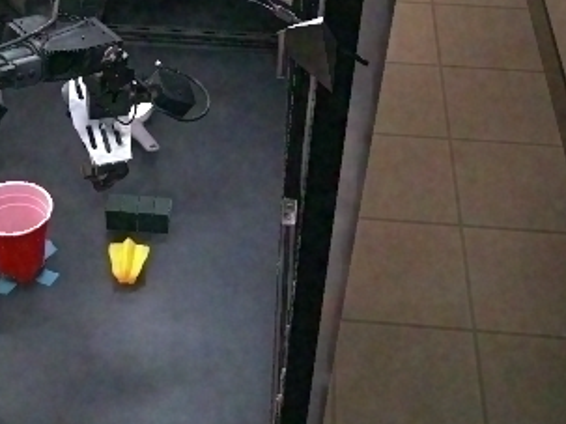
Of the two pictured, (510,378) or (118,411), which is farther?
(510,378)

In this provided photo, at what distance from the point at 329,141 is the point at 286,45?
0.084 meters

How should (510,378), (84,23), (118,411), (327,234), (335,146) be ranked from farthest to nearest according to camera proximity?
1. (510,378)
2. (118,411)
3. (84,23)
4. (327,234)
5. (335,146)

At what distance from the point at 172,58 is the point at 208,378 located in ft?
2.237

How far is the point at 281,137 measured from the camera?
1.607 meters

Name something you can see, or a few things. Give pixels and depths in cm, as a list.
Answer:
- yellow starfruit (135, 256): 134.6 cm

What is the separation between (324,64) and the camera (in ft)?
1.871

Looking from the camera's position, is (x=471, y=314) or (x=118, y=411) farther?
(x=471, y=314)

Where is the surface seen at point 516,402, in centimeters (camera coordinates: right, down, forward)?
(48.6, 40.1, 222.8)

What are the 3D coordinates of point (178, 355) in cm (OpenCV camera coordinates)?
(-12.9, 17.8, 127.0)

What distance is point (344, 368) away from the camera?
2.256m

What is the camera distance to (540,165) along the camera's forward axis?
2824 mm

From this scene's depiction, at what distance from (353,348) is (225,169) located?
87.7 cm

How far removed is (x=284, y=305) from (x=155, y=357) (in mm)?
181

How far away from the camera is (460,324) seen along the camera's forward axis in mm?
2381

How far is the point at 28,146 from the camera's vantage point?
1549mm

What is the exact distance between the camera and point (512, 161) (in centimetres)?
282.8

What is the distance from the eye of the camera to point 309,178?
0.639 metres
